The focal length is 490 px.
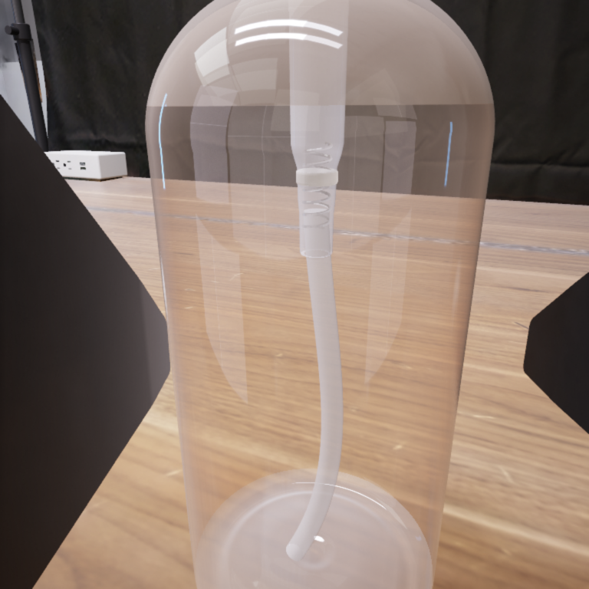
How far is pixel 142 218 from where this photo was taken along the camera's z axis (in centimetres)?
60.3

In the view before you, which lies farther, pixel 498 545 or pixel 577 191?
pixel 577 191

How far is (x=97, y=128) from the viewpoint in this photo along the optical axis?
38.81 inches

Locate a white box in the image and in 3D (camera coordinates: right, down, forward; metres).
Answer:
[110, 161], at (-0.342, -0.248, 0.907)

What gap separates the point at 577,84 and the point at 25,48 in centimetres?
100.9

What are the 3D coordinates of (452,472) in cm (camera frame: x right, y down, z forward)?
(6.0, 6.7, 18.3)

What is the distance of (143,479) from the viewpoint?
0.594ft

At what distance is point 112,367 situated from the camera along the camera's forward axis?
7.1 centimetres

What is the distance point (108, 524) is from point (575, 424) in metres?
0.191

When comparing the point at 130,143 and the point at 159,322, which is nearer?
the point at 159,322

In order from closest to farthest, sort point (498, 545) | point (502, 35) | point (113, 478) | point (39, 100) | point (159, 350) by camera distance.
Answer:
point (159, 350), point (498, 545), point (113, 478), point (502, 35), point (39, 100)

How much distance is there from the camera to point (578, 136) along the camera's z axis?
0.645 meters

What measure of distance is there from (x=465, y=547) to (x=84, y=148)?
1069 millimetres

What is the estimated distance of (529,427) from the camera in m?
0.209

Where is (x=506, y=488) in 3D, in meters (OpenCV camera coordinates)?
(0.076, 0.070, 0.176)

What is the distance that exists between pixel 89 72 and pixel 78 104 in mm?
73

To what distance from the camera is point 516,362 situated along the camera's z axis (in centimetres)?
26.1

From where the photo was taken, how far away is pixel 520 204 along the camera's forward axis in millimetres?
670
